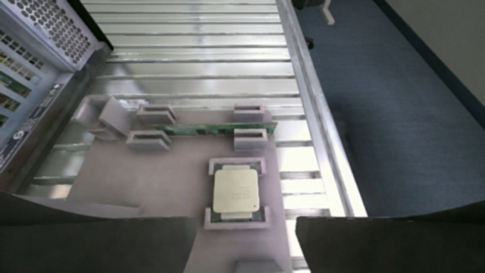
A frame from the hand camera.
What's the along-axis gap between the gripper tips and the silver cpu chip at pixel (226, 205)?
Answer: About 47 mm.
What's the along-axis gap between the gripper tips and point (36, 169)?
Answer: About 85 mm.
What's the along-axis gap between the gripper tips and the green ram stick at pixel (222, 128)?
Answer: About 98 mm.
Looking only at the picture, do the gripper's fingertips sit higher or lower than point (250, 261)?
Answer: Higher.
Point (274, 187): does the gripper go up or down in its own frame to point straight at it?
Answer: Down.
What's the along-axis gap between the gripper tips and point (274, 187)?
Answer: About 71 mm.
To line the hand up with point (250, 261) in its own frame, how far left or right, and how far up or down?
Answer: Right 5 mm and down 63 mm.
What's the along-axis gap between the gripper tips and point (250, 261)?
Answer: About 25 mm.
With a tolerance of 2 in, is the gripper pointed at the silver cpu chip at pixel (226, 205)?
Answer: Yep.
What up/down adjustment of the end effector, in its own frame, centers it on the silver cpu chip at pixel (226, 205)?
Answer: Down 25 mm.
